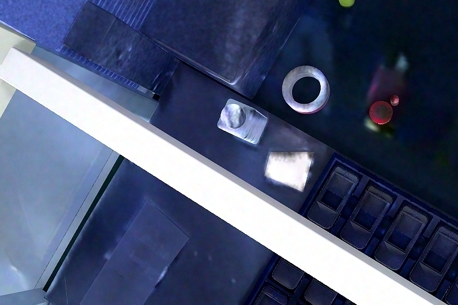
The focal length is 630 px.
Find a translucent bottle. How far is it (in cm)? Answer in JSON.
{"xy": [241, 125], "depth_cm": 104.1}
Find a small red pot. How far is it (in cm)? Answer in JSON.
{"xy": [384, 110], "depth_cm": 108.2}
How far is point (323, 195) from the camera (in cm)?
109.5
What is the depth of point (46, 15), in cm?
96.9
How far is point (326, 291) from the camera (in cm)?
106.9
